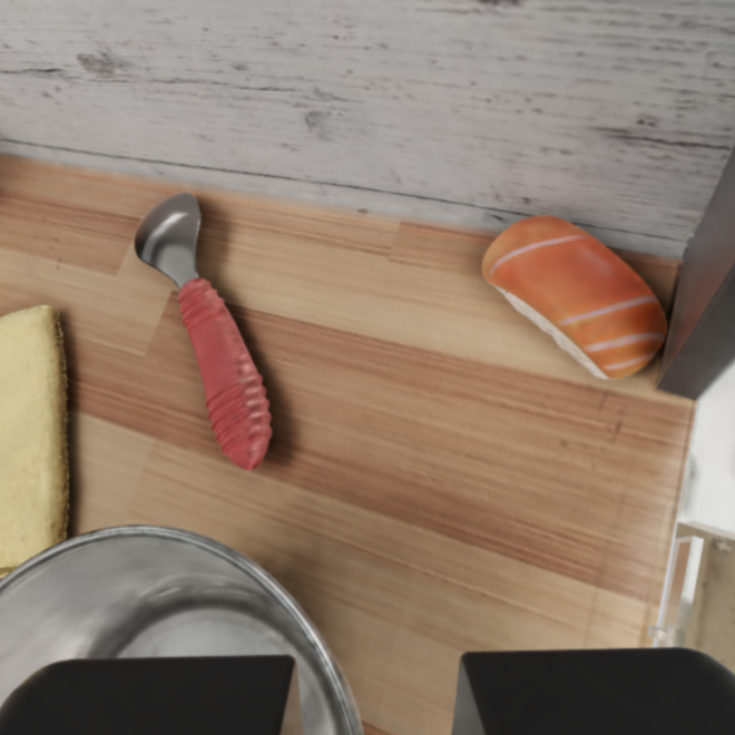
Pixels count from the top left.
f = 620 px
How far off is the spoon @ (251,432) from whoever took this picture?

21.6 centimetres.

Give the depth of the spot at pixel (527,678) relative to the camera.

4.4 centimetres.

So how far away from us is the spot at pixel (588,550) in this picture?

19.3 centimetres.

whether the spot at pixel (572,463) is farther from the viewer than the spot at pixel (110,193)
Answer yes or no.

No.

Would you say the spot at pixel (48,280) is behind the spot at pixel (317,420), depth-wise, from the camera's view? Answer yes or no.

Yes.

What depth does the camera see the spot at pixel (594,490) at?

19.7 centimetres.

